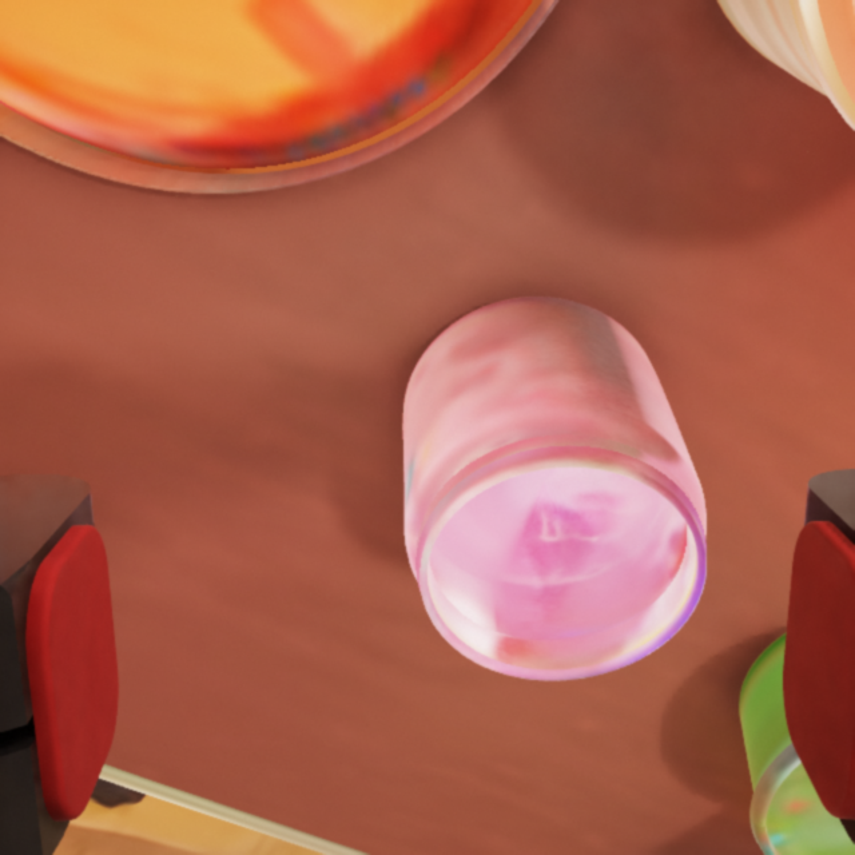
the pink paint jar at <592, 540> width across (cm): 8
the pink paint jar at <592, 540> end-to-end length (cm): 12
